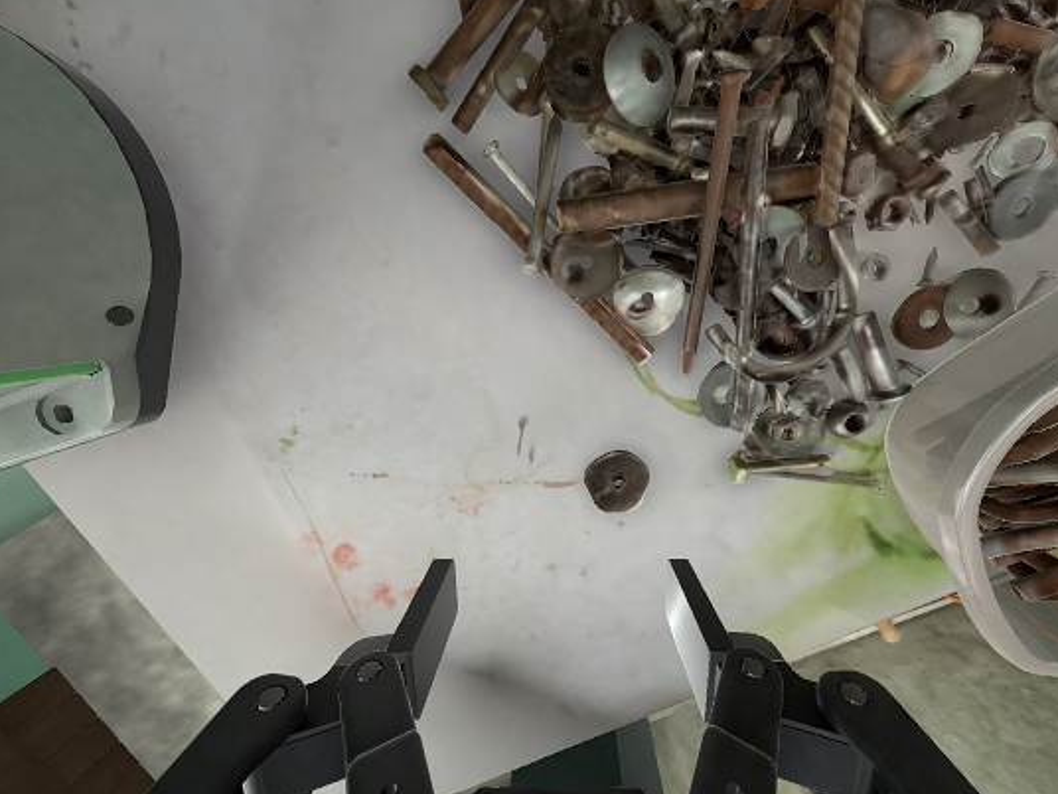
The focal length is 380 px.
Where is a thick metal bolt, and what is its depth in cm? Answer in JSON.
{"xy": [869, 346], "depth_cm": 17.2}
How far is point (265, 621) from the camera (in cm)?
21.4
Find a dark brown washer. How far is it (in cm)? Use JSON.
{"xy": [624, 467], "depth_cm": 19.2}
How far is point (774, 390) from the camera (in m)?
0.181
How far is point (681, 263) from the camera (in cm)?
17.3
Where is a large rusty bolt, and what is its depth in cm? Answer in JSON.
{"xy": [431, 83], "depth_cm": 14.8}
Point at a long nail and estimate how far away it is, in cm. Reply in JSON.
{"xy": [547, 178], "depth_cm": 15.4}
